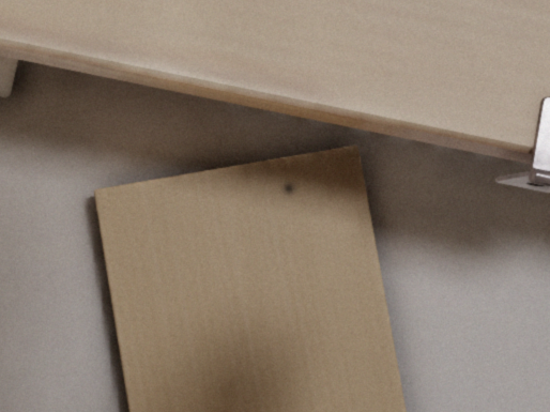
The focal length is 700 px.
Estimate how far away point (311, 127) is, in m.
0.201
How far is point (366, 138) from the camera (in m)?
0.201
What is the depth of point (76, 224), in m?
0.197
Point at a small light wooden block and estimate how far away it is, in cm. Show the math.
Position in the image: (258, 296)
Endpoints: (117, 341), (385, 295)
Size in the image = √((385 − 117)² + (341 − 295)²) = 272 px
True size ≈ 7.2 cm
Distance from the camera = focal length × true size / size in the image = 700 × 7.2 / 272 = 18.5 cm
